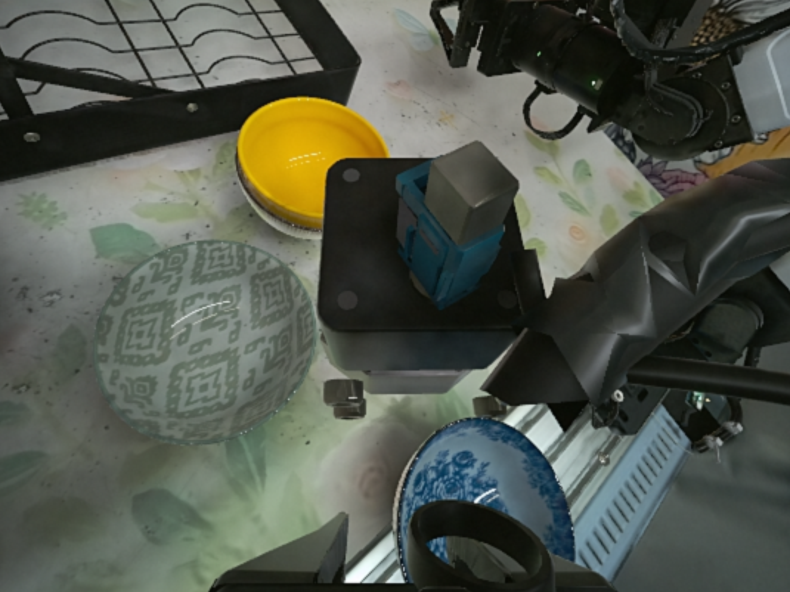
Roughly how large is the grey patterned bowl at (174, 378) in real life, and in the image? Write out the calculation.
Physical size ≈ 11.7 cm
Opposite edges: (204, 240), (204, 444)
Size in pixels = 444 - 240 = 204 px
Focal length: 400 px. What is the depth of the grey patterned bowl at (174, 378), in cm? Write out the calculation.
Depth = focal length · physical size / size in pixels = 400 · 11.7 / 204 = 22.9 cm
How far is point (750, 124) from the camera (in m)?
0.26
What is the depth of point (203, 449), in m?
0.25
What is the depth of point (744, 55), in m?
0.25
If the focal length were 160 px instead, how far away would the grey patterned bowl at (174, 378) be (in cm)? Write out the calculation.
Depth = focal length · physical size / size in pixels = 160 · 11.7 / 204 = 9.2 cm
